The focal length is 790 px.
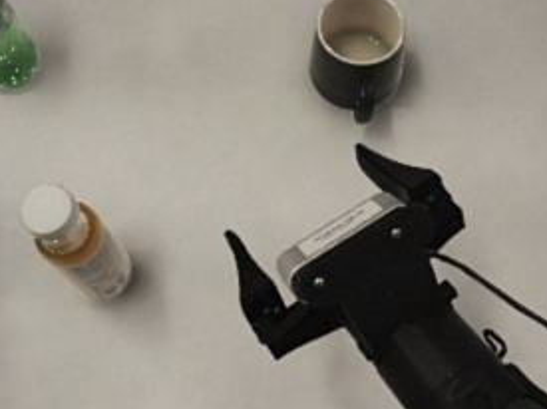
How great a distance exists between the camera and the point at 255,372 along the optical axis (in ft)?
2.334

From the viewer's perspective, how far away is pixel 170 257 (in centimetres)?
74.6

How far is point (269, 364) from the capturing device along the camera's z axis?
71.3 cm

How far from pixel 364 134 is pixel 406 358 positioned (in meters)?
0.386

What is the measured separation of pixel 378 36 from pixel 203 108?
194 mm

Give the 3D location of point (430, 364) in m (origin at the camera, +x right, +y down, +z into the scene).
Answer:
(0.082, 0.082, 0.418)

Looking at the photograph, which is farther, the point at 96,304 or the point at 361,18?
the point at 361,18

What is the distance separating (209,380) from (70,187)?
0.227 m

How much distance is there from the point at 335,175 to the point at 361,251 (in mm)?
368

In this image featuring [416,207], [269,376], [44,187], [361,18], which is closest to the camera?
[416,207]

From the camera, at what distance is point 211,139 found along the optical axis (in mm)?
784

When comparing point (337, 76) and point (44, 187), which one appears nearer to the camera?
point (44, 187)

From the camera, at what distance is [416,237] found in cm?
41.3

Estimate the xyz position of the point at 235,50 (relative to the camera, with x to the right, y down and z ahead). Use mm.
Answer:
(-39, -161, 816)

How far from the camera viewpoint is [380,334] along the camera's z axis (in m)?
0.431

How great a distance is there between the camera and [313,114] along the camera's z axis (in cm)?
79.0

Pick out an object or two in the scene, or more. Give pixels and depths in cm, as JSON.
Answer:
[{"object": "mug", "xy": [370, 44], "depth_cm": 80.2}, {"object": "orange juice bottle", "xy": [106, 269], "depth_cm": 66.0}]

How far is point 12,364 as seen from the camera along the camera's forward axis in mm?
719
